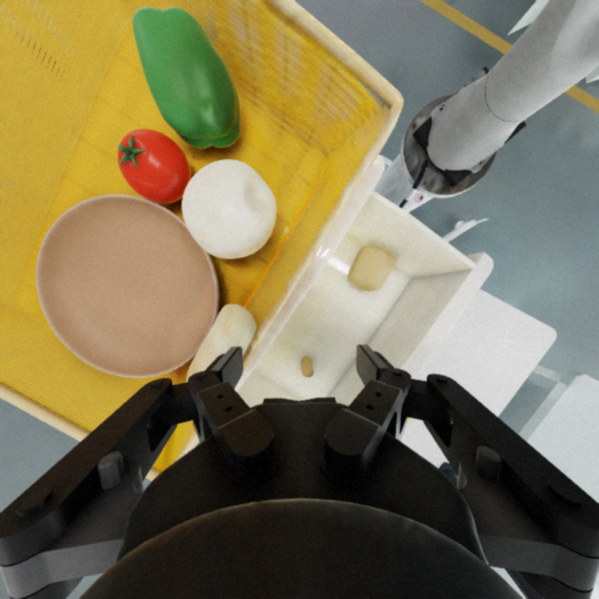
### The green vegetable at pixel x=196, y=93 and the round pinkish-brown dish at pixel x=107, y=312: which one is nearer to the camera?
the green vegetable

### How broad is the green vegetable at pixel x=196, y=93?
around 6.5 cm

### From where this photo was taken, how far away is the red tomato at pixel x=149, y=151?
around 16.5 cm

